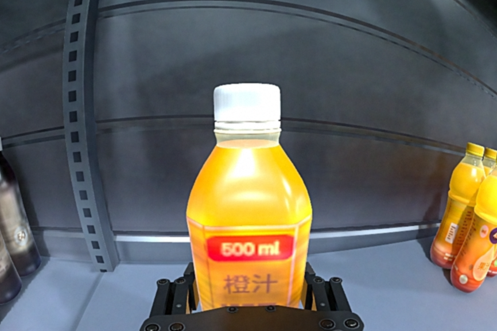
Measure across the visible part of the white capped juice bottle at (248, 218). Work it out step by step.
Actual span ≈ 5.8 cm
Edges: (186, 220), (312, 216)
Span in pixels = √((312 - 186)² + (220 - 216)²) = 126 px
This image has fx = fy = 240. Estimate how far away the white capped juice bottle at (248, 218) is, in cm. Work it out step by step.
Depth = focal length · actual span / span in pixels = 240 · 5.8 / 126 = 11.0 cm
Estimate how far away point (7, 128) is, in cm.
22.5
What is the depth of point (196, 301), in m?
0.127
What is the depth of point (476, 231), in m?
0.218
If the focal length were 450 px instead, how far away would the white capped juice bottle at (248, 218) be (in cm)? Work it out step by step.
Depth = focal length · actual span / span in pixels = 450 · 5.8 / 126 = 20.7 cm
